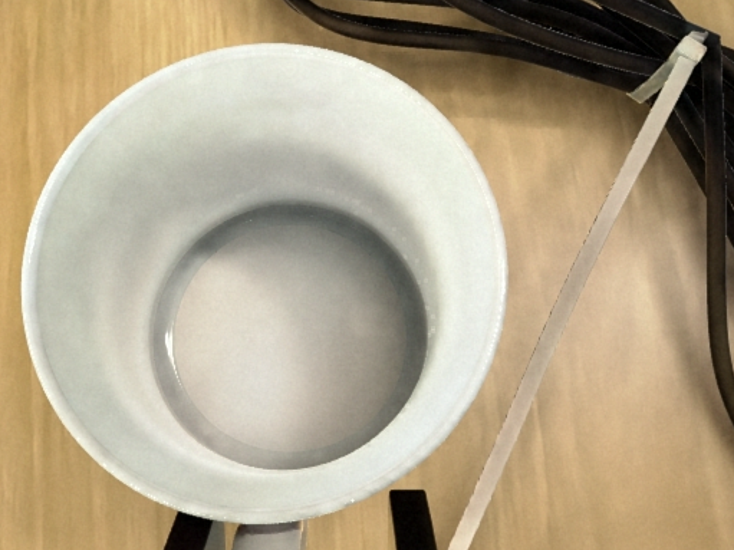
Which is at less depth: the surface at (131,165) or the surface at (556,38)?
surface at (131,165)

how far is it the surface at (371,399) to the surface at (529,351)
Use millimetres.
53

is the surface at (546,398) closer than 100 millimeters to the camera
nope

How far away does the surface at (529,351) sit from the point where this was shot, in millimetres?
226

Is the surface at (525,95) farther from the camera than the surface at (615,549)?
yep

